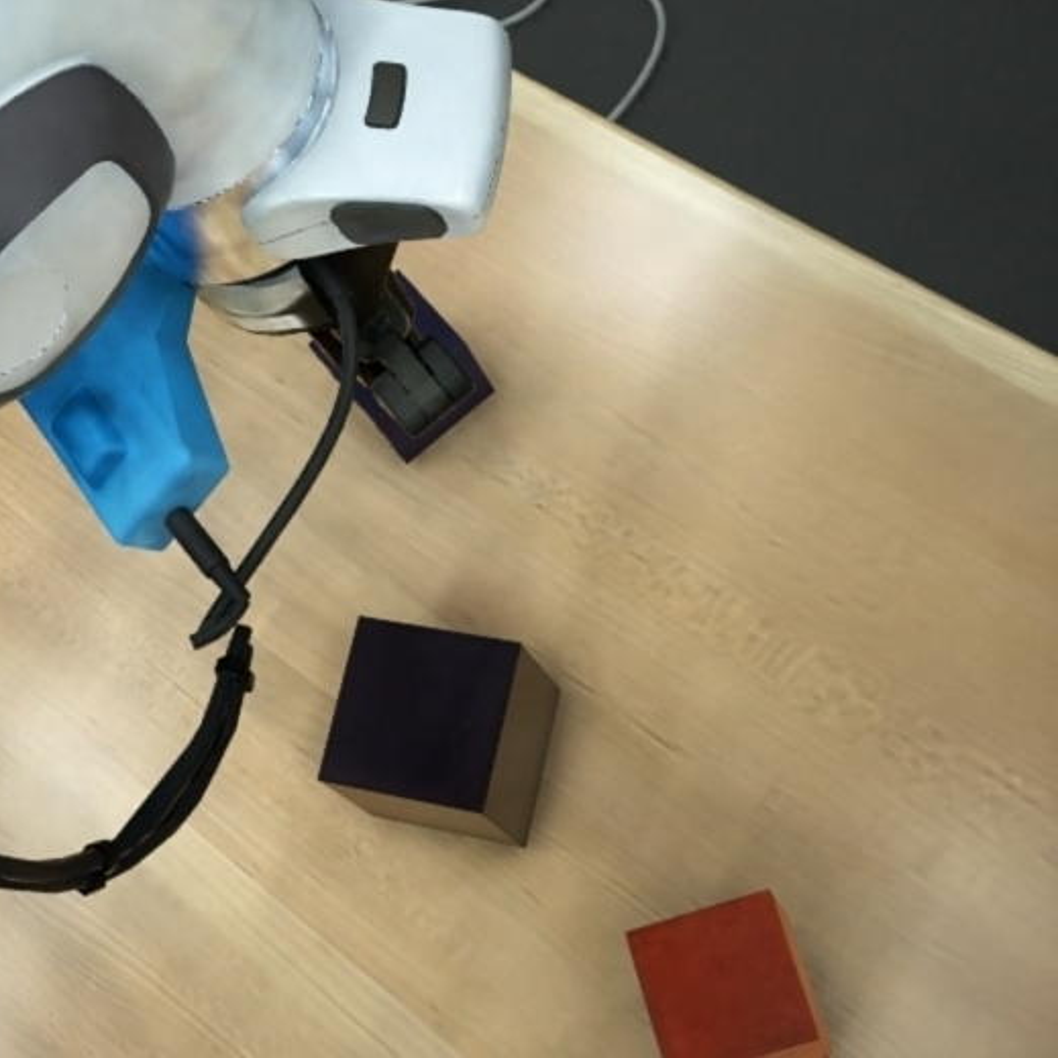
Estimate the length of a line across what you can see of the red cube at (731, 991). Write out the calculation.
Real size ≈ 5.4 cm
Edges: (650, 1016), (805, 970)
Size in the image = √((805 - 650)² + (1016 - 970)²) = 162 px
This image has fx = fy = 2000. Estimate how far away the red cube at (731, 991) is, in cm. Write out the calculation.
Distance from the camera = focal length × real size / size in the image = 2000 × 5.4 / 162 = 66.7 cm
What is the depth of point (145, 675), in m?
0.872
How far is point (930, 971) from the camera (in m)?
0.721
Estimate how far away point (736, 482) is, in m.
0.811
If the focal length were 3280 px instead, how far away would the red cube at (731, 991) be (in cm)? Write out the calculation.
Distance from the camera = focal length × real size / size in the image = 3280 × 5.4 / 162 = 109.3 cm
